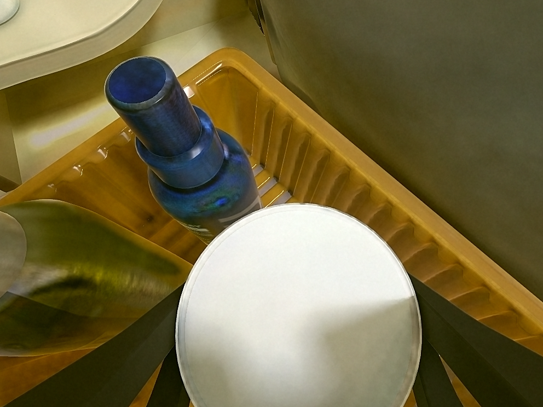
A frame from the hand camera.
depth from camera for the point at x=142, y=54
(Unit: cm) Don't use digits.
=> twenty-nine centimetres
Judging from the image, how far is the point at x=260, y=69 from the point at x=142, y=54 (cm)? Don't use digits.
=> fifteen centimetres
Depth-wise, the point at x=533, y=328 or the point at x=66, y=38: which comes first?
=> the point at x=533, y=328
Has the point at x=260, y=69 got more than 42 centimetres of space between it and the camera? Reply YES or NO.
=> NO
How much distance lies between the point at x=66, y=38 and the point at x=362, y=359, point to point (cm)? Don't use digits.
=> twenty centimetres
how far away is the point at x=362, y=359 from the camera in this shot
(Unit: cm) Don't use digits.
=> eight centimetres
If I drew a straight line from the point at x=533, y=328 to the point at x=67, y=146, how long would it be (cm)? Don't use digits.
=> thirty-two centimetres
